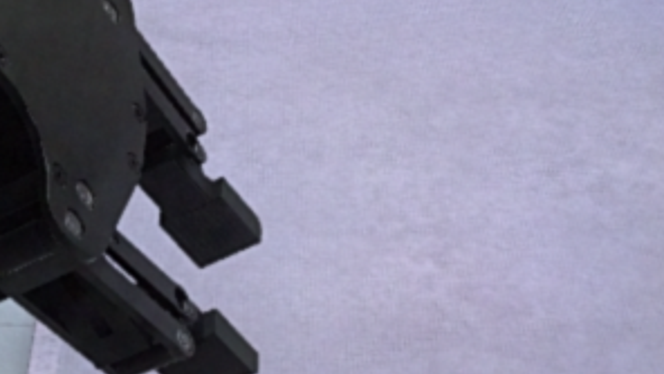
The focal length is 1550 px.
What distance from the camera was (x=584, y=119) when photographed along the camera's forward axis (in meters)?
0.523

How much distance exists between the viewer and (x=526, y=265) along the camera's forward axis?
1.500ft

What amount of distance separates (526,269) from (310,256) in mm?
64

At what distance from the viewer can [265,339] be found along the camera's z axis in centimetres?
42.1

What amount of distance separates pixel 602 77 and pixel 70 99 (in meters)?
0.278

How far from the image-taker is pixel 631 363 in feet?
1.399

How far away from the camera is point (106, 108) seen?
1.061ft

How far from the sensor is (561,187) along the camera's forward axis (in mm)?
490

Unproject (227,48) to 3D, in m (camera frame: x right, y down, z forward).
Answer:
(-0.036, -0.048, 0.540)

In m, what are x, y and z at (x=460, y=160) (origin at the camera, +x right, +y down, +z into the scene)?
(0.041, -0.009, 0.498)

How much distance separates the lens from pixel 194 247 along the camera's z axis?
37.8 cm

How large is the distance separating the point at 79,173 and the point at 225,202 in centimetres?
7.1

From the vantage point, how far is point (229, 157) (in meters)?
0.488

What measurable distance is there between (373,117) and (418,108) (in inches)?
0.66

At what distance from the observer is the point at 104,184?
1.013 feet

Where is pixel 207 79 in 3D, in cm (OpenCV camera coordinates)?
(-4.2, -3.6, 52.3)
